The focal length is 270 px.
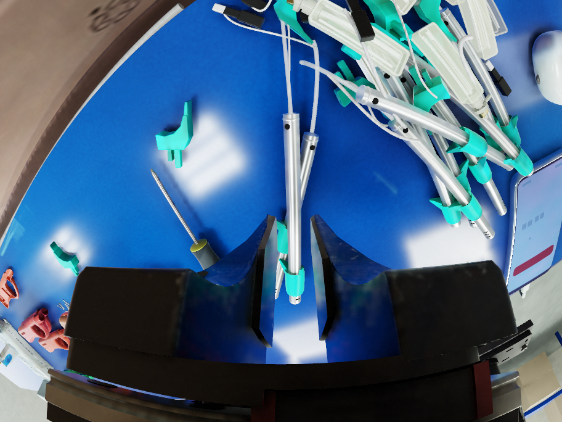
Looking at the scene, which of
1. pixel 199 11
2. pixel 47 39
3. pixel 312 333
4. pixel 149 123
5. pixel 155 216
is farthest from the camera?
pixel 312 333

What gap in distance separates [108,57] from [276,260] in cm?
18.1

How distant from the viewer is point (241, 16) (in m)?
0.114

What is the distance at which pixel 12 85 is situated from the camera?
0.069 metres

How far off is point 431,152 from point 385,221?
0.217ft

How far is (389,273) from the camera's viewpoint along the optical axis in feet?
0.107

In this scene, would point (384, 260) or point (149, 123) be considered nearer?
point (149, 123)

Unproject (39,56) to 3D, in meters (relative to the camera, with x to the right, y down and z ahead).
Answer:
(-0.103, -0.067, 0.071)

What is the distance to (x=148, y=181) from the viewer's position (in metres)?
0.171

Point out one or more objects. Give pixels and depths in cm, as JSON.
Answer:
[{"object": "phone", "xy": [532, 213], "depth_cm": 16.7}, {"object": "silver nozzle tube", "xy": [291, 147], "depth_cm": 14.2}, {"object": "translucent plastic container", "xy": [463, 91], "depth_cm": 11.1}]

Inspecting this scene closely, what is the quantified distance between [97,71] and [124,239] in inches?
5.32

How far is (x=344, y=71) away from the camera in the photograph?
0.129 meters

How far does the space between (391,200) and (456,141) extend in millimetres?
62

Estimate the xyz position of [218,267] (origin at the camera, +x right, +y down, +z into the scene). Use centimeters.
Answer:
(-2.0, 1.8, 8.3)

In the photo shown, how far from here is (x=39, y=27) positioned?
5.5cm

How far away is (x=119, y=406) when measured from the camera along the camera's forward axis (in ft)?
0.095

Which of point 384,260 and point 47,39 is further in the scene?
point 384,260

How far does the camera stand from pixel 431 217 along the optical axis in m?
0.182
